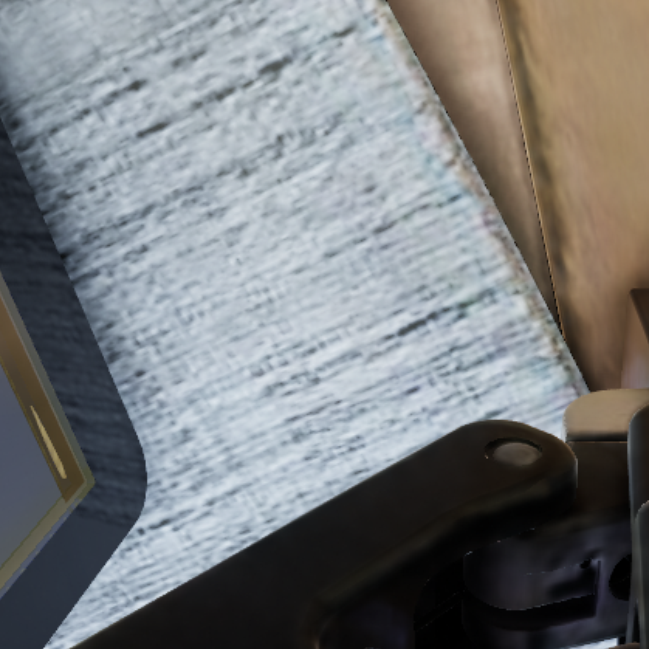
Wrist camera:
The camera sees the point at column 559, row 67 at a depth of 0.15 m.
The estimated distance from the point at column 595, row 230 to the point at column 307, row 460 is 0.05 m.
Taking the point at column 597, row 587 as the reference, the point at column 174, row 459 is farther away by 0.06 m.
Looking through the camera, the point at column 307, row 460 is about 0.18 m away.
Along the camera's viewing axis, the point at column 595, row 230 is 0.16 m out.
